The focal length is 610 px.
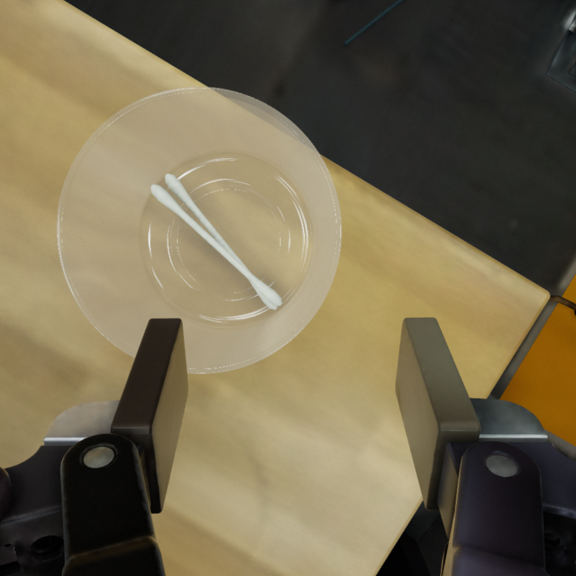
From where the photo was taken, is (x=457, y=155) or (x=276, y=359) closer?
(x=276, y=359)

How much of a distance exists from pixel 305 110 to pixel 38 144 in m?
0.778

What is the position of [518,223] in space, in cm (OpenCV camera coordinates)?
(38.4, -10.7, 102.0)

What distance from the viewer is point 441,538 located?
3.429 ft

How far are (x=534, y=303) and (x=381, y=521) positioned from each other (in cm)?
12.5

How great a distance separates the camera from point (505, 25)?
1.005 metres

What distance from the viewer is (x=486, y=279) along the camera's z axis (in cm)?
28.4

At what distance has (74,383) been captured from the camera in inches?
11.30

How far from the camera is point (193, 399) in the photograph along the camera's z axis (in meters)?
0.287

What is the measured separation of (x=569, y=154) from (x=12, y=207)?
959 mm

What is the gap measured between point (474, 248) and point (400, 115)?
0.781 meters

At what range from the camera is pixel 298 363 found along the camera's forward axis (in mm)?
286

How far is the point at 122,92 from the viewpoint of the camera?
28.1 centimetres

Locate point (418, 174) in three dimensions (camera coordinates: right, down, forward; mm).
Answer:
(217, -188, 1016)

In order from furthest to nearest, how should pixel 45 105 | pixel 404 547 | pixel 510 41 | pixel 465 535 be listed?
1. pixel 510 41
2. pixel 404 547
3. pixel 45 105
4. pixel 465 535

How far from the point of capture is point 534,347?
1.028m

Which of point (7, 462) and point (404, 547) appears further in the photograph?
point (404, 547)
